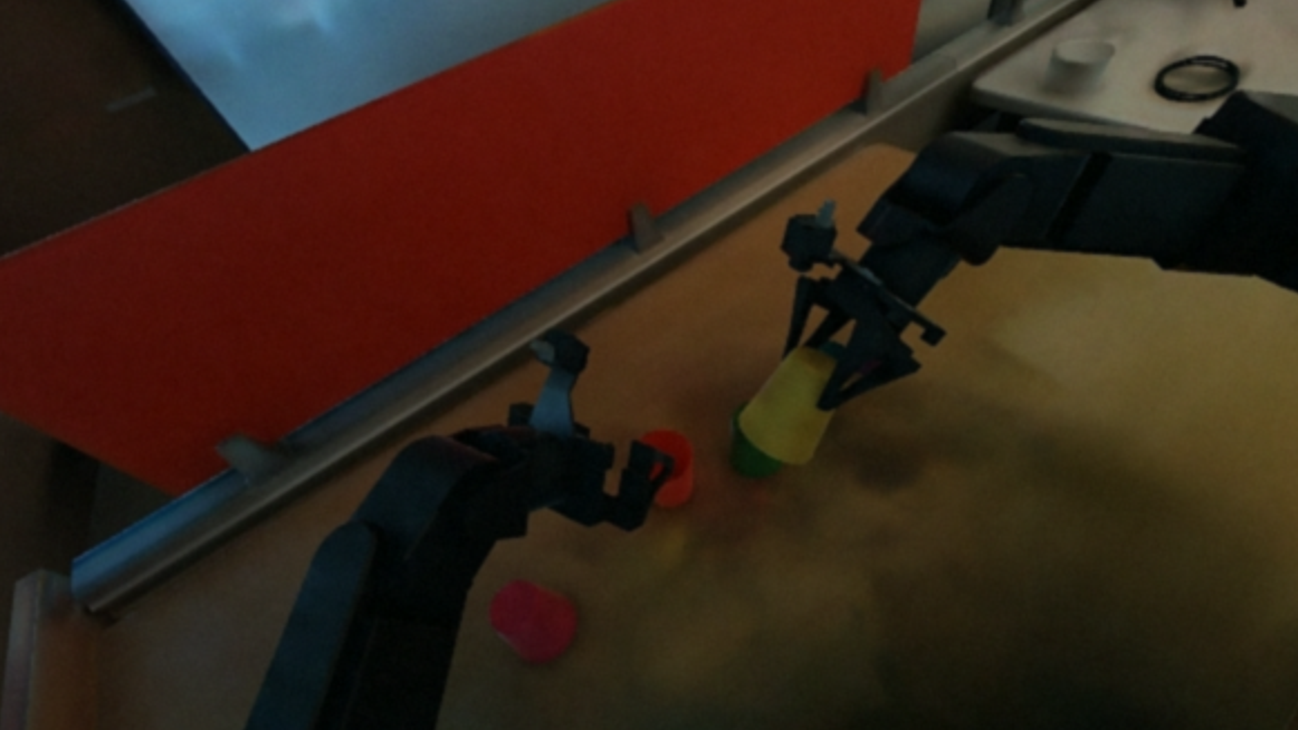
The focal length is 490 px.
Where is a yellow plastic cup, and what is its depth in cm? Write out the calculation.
Location: (791, 436)
Edge pixels: (768, 381), (826, 428)
Span in pixels = √((826 − 768)² + (428 − 381)²) = 75 px
Physical span ≈ 6.3 cm
Depth = focal length × physical span ÷ span in pixels = 490 × 6.3 ÷ 75 = 41.2 cm
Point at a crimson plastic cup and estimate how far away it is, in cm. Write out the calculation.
Location: (541, 632)
Edge pixels: (516, 651), (547, 589)
Span in pixels = √((547 − 516)² + (651 − 589)²) = 69 px
Physical span ≈ 6.9 cm
Depth = focal length × physical span ÷ span in pixels = 490 × 6.9 ÷ 69 = 49.0 cm
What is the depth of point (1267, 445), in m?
0.57
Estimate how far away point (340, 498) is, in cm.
71.4
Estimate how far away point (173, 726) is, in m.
0.56
